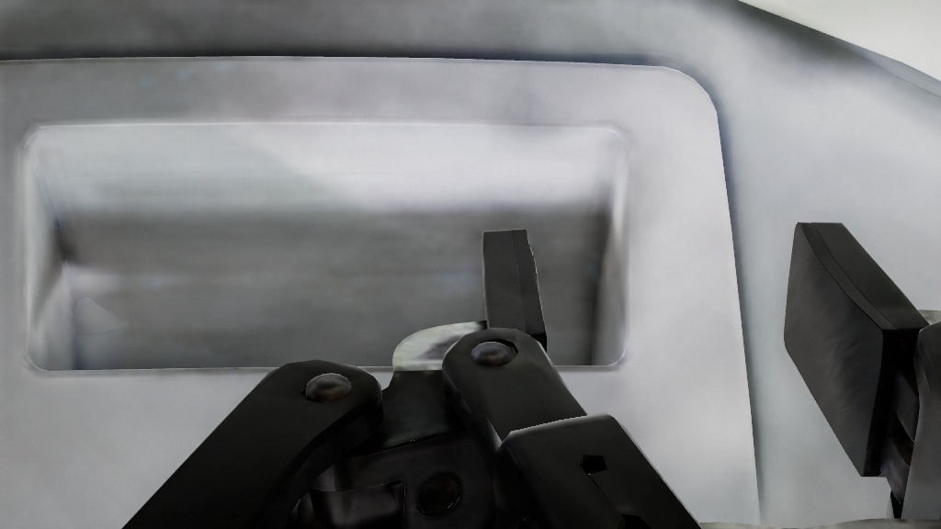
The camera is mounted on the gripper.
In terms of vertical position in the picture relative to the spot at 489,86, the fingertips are further down.
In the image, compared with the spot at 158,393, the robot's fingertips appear higher.
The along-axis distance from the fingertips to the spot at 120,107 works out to 3.4 centimeters.
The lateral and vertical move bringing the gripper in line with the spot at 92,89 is 9.4 centimeters left and 2.1 centimeters up.
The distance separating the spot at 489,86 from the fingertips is 5.0 centimeters.
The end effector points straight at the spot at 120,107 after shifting 8.9 centimeters left and 1.9 centimeters up.
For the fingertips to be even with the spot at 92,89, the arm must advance 3.7 centimeters.
